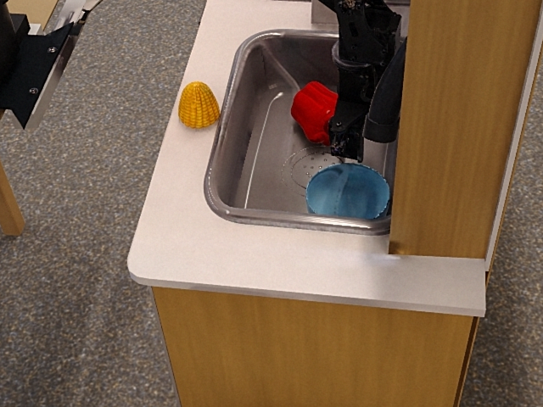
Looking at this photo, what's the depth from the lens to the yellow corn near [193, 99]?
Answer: 0.824 m
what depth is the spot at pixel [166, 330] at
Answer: 0.874 m
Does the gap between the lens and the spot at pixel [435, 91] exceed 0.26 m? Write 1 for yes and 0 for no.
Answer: 1
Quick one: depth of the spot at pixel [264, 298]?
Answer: 0.808 m
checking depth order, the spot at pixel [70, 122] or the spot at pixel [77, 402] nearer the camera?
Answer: The spot at pixel [77, 402]
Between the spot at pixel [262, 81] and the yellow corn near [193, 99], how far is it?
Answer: 0.147 m
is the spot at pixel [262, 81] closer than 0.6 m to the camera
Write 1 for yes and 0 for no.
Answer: 0
